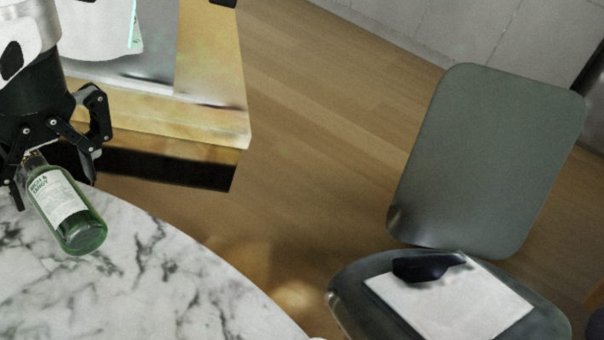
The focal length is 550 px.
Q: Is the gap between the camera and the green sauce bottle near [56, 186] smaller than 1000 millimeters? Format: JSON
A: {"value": true}
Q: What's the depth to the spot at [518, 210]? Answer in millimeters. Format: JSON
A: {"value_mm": 1266}
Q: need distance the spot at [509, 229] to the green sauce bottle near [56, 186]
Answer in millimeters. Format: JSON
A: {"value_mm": 1041}
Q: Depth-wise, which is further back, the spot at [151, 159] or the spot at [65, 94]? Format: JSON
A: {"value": "spot at [151, 159]"}
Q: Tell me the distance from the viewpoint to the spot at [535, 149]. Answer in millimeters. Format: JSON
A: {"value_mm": 1204}
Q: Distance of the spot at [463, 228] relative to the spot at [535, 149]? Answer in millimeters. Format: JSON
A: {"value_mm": 234}
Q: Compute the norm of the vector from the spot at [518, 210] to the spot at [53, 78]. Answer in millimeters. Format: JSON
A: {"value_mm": 1077}
